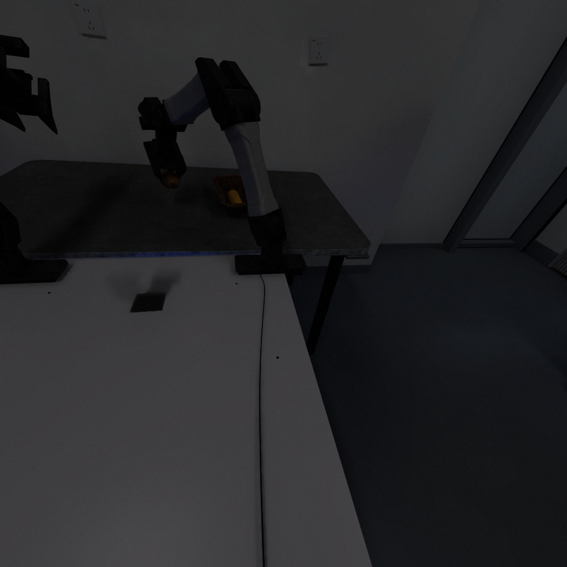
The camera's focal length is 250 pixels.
Operator: Nearer to camera: point (146, 338), or point (340, 66)?
1. point (340, 66)
2. point (146, 338)
Robot: 2. point (146, 338)
Operator: Give the depth of point (227, 489) relative to the camera.
1. 0.24 m
2. 0.70 m
3. 0.34 m
4. 0.49 m
Robot: 3. 0.34 m
Operator: Camera distance of point (84, 121)?
1. 0.60 m
2. 1.11 m
Robot: 2. 1.11 m
Operator: What's the range from the camera to point (127, 242)?
1. 0.76 m
2. 1.59 m
3. 3.32 m
4. 6.93 m
Robot: 1. 0.76 m
Operator: What's the camera's distance to point (167, 279)?
1. 0.44 m
2. 0.65 m
Robot: 2. 0.65 m
Operator: Depth estimate for point (408, 444), please.
1. 1.12 m
2. 2.28 m
3. 0.55 m
Robot: 1. 1.12 m
Operator: Roughly how far is point (227, 489) from point (167, 279) in the actual scene?
1. 0.33 m
2. 0.48 m
3. 0.69 m
Robot: 2. 0.48 m
